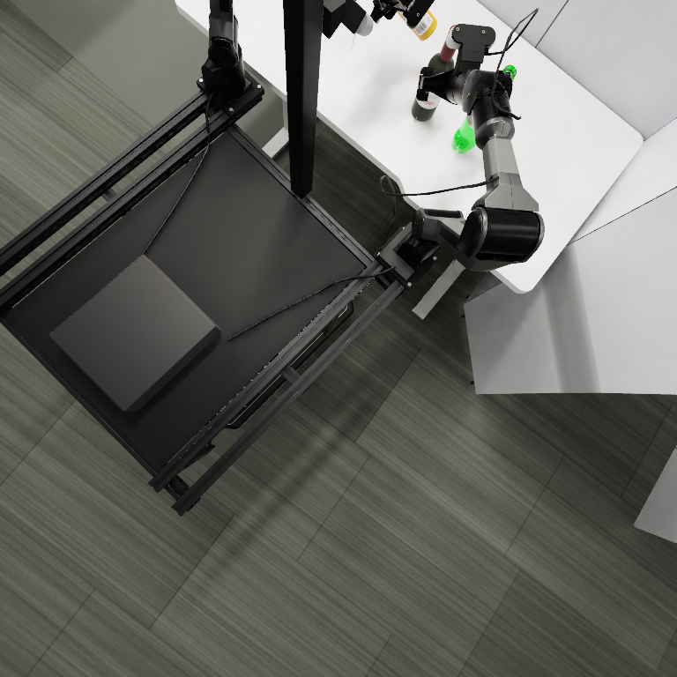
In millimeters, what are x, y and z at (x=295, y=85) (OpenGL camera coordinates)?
(-69, 412, -645)

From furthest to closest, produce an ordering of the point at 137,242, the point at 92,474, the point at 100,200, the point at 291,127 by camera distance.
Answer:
the point at 100,200, the point at 92,474, the point at 137,242, the point at 291,127

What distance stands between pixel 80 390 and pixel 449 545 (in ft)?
4.79

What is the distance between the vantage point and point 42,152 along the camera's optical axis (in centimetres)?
170.1

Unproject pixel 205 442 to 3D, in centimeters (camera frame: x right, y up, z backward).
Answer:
(-29.3, -22.9, -87.8)

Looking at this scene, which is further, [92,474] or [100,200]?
[100,200]

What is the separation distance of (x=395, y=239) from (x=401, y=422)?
0.94 metres

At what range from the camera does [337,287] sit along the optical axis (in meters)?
0.98

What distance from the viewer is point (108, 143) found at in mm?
1734

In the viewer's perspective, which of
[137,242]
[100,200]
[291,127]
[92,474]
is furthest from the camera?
[100,200]

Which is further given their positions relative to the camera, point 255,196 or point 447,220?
point 255,196

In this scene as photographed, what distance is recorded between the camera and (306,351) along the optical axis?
1.59m

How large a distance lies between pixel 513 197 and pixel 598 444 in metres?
1.63

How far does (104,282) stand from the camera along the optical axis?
0.93 meters

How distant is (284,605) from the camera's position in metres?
1.53

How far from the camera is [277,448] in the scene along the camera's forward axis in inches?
63.57

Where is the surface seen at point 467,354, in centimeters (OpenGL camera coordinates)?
(56.9, -7.2, -174.8)

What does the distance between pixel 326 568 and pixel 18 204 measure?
1.96 metres

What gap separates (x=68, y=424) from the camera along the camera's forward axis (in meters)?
1.55

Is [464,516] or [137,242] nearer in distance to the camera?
[137,242]

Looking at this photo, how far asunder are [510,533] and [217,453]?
1256 mm

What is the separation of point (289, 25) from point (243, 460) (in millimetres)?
1431

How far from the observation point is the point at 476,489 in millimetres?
1667
